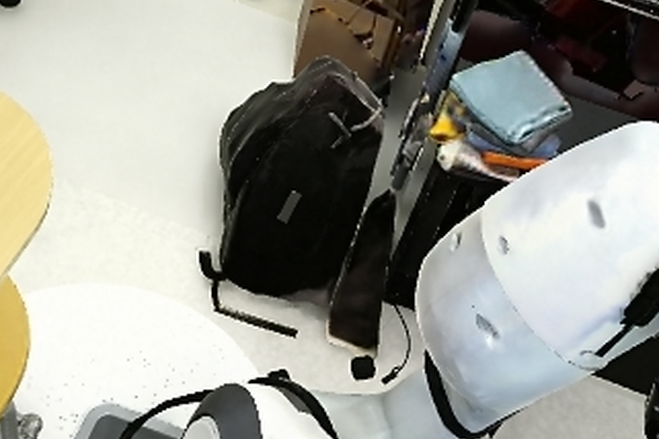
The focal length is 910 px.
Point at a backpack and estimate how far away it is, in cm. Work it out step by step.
Pixel: (274, 189)
Endpoints: (251, 323), (323, 57)
Apparent size = sqrt((323 - 251)**2 + (323 - 57)**2) = 276 px
Physical size ~ 57.6 cm
Depth = focal length * physical size / apparent size = 910 * 57.6 / 276 = 189.9 cm
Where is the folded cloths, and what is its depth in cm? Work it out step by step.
Pixel: (495, 109)
Endpoints: (446, 96), (562, 142)
Apparent size = sqrt((562 - 446)**2 + (142 - 96)**2) = 125 px
Physical size ~ 23.3 cm
Depth = focal length * physical size / apparent size = 910 * 23.3 / 125 = 169.6 cm
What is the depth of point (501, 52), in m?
2.05
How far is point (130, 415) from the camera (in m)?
1.06
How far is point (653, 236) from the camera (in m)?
0.43
